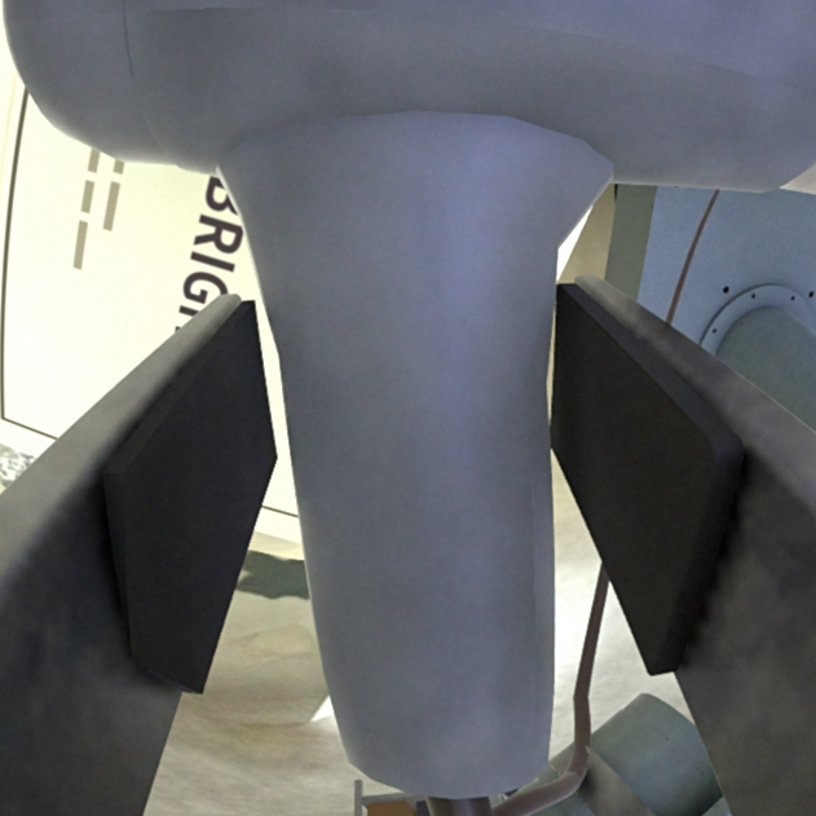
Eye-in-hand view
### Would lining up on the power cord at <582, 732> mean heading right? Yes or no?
Yes.

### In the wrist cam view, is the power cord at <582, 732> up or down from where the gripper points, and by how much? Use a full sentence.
In the wrist view, the vertical jog that puts the tool tip in line with the power cord at <582, 732> is 0.148 m down.

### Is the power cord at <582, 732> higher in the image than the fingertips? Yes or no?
No.

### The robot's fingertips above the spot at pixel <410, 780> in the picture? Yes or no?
Yes.

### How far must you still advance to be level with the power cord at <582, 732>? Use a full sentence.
Measured along the approach axis, the fingertips are short of the power cord at <582, 732> by 0.027 m.

